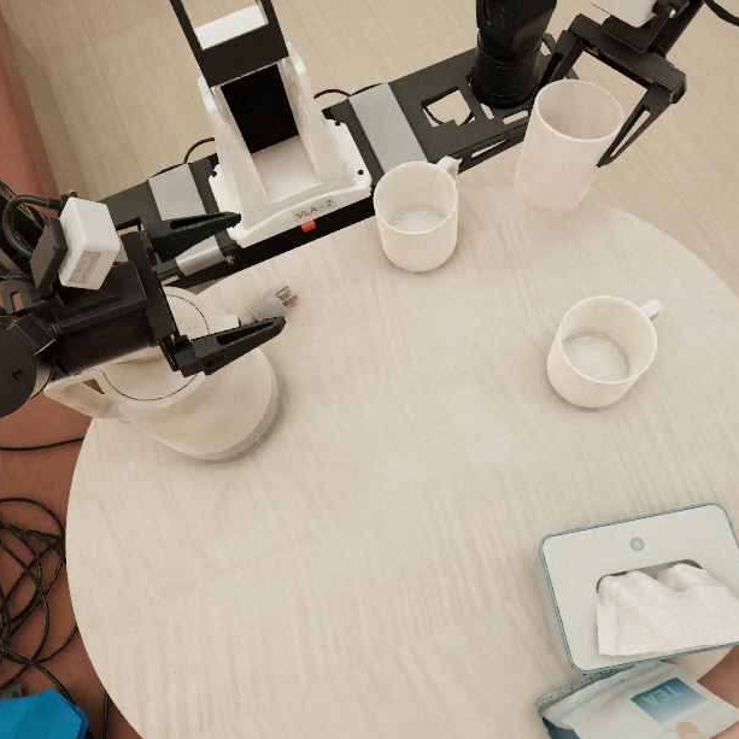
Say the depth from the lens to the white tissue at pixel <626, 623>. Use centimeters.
52.8 centimetres
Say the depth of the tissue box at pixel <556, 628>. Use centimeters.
57.4 centimetres
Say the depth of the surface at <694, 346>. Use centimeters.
70.4 centimetres
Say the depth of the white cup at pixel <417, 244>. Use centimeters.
70.4 centimetres
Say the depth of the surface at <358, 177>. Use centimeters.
84.6 centimetres
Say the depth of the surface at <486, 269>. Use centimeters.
76.3 centimetres
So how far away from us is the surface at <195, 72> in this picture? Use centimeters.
191.6 centimetres
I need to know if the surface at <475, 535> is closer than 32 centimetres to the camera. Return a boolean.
false
